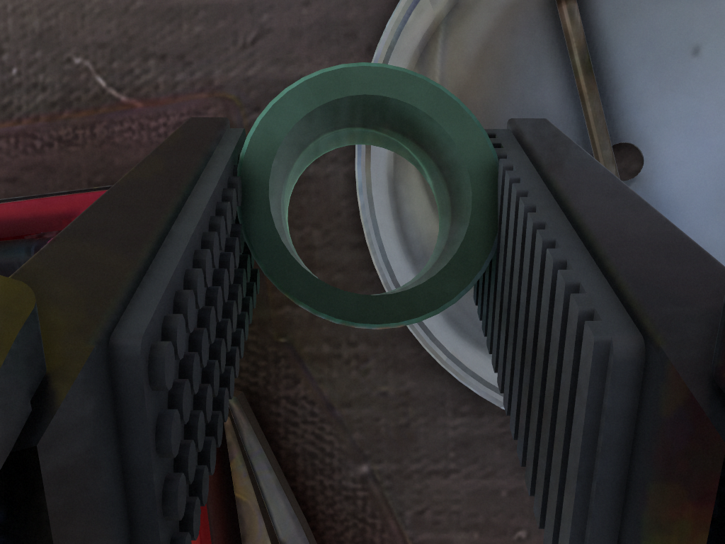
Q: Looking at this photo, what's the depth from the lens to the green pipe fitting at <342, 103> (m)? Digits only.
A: 0.094
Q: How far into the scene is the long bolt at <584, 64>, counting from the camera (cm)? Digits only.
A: 15.7
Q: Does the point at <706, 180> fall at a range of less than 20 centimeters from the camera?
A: yes
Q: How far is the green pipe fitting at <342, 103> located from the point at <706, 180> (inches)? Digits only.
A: 3.7
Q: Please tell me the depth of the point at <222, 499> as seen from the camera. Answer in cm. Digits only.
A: 17.7
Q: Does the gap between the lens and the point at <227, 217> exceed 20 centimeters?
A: no
